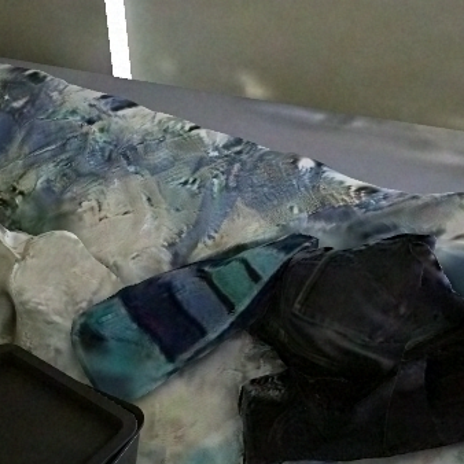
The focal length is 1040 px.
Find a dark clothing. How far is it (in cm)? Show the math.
Location: (335, 356)
Endpoints: (357, 247), (388, 456)
Apparent size = √((388 − 357)² + (456 − 247)²) = 211 px
Physical size ≈ 29.1 cm
Depth = focal length × physical size ÷ apparent size = 1040 × 29.1 ÷ 211 = 143.4 cm
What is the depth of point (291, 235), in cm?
155.2
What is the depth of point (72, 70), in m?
2.15
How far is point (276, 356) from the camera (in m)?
1.53
